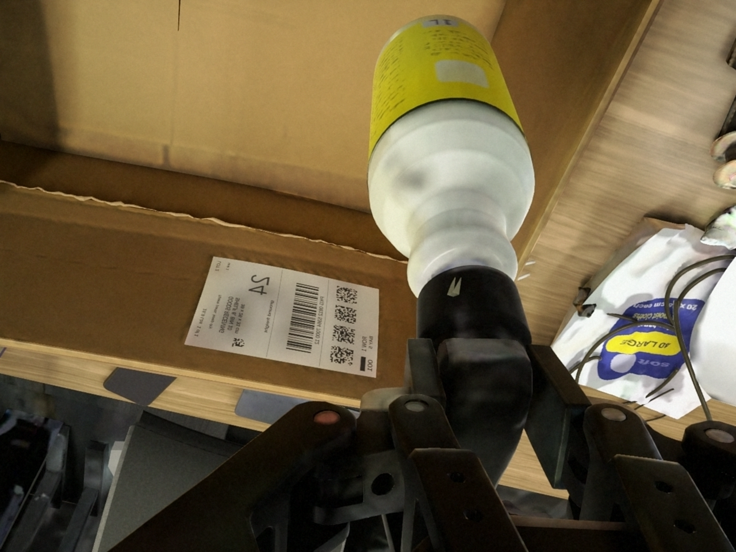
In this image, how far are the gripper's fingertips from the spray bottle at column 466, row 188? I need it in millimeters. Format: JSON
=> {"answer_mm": 69}
